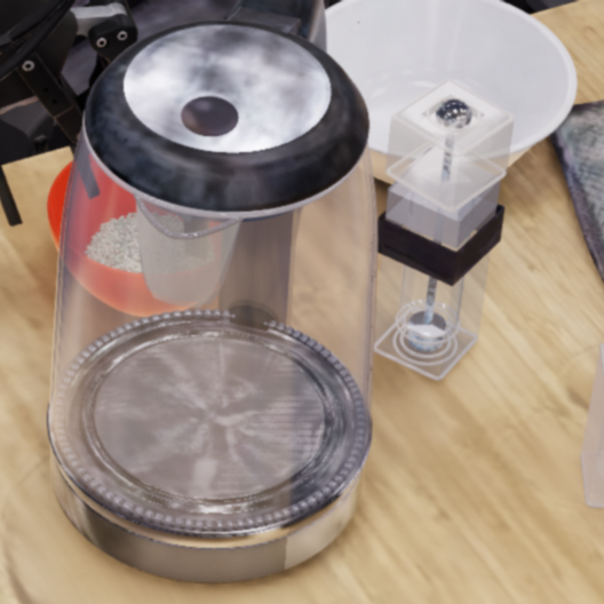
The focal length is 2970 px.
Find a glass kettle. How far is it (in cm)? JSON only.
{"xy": [236, 181], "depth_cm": 126.9}
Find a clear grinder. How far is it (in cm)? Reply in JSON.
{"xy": [416, 315], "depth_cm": 150.1}
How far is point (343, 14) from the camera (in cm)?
166.8
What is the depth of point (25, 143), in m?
1.733
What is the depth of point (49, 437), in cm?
143.7
